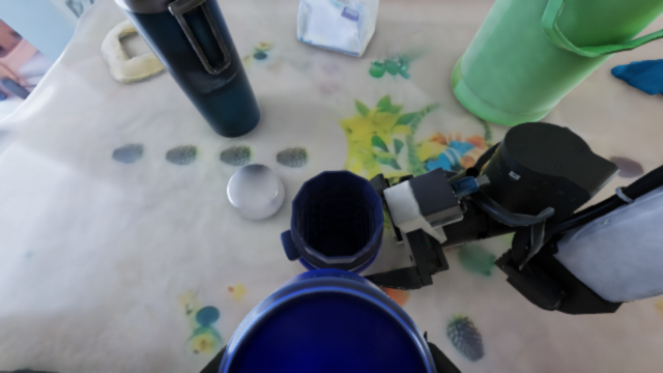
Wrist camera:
farther target (pixel (387, 343), the blue cloth at (644, 76)): The blue cloth at (644, 76)
farther target (pixel (191, 32), the silver bottle cap at (259, 189)): The silver bottle cap at (259, 189)
farther target (the blue drink container at (347, 213), the dark teal bottle at (223, 93)): The dark teal bottle
farther target (pixel (391, 4), pixel (482, 79)): Pixel (391, 4)
farther target (pixel (210, 175), pixel (277, 361)): Pixel (210, 175)
lens-to-pixel (406, 167) distance: 0.364 meters
